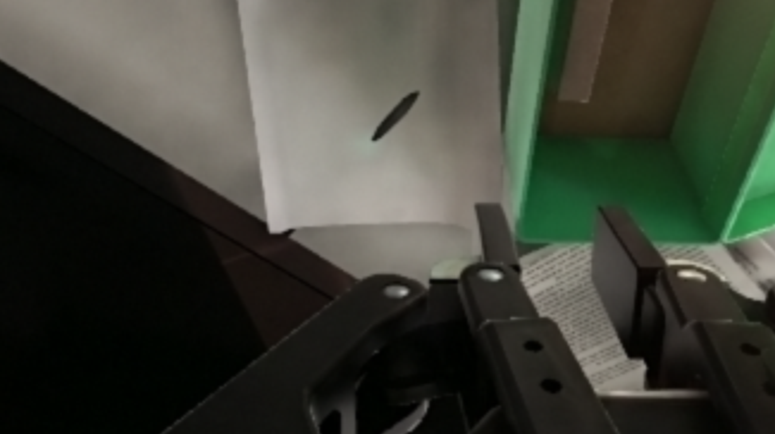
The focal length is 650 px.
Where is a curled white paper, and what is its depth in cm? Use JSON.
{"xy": [332, 39], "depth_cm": 23.9}
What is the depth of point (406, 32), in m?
0.241
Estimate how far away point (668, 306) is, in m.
0.116
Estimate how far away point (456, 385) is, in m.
0.122
